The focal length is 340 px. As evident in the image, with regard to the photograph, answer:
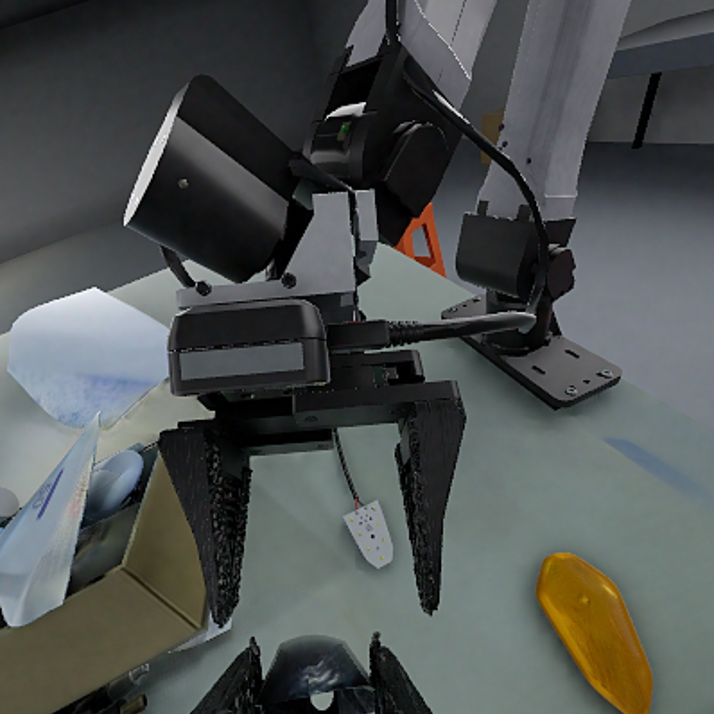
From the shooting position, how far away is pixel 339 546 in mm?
273

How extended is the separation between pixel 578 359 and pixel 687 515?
15.1 cm

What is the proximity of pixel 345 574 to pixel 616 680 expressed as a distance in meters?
0.166

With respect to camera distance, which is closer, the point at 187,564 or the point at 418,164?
the point at 418,164

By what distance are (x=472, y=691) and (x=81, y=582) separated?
10.14 inches

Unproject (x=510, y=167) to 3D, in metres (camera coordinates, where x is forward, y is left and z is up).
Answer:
(0.190, -0.077, 0.096)

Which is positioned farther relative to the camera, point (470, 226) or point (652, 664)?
point (470, 226)

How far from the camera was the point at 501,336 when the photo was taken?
14.70 inches

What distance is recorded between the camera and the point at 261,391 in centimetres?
14.7

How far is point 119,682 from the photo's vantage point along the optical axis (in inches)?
8.34

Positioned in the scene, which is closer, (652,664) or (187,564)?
(652,664)

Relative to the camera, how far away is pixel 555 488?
0.280 meters

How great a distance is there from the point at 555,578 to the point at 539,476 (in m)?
0.084

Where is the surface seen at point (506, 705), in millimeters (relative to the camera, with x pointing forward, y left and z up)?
(187, -83, -203)

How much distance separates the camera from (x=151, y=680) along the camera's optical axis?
8.66 inches

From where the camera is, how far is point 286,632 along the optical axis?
231 mm

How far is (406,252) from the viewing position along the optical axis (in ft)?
5.224
